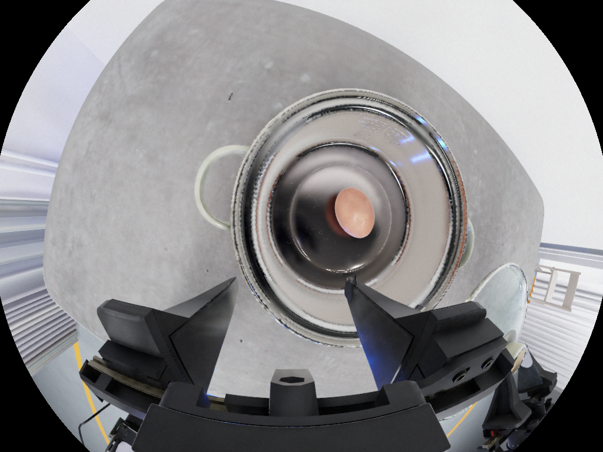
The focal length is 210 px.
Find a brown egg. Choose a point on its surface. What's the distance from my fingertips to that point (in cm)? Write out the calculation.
Where the fingertips would meet: at (292, 286), depth: about 12.9 cm
Brown egg: at (351, 204), depth: about 21.1 cm
Ahead = object depth - fingertip depth = 21.1 - 12.9 = 8.2 cm
Right of the fingertips: about 5.6 cm
Down from the fingertips: about -6.0 cm
Total distance = sqrt(ahead^2 + right^2 + down^2) = sqrt(8.2^2 + 5.6^2 + (-6.0)^2) = 11.6 cm
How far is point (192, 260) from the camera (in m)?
0.27
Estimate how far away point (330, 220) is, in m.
0.25
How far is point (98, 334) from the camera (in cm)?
24.1
